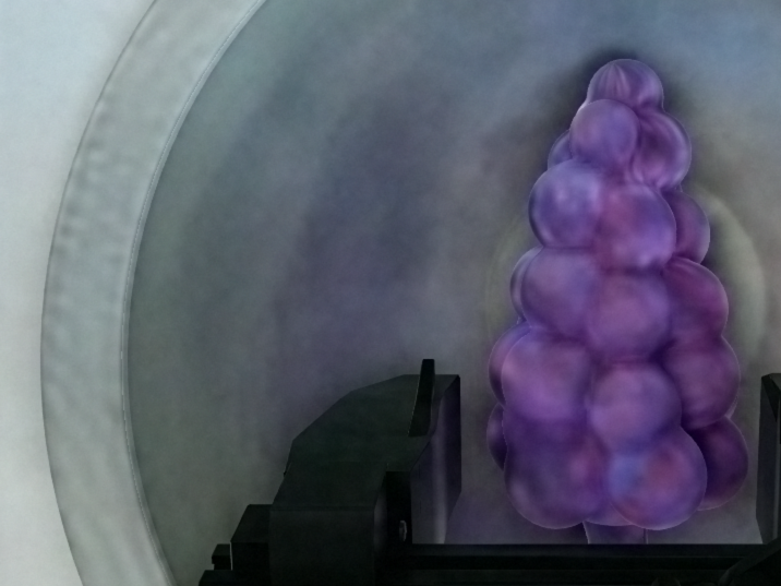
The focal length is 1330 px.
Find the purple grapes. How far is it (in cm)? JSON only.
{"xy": [628, 317], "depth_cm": 19.4}
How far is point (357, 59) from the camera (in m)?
0.201
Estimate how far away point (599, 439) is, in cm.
19.6
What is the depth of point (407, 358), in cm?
22.4
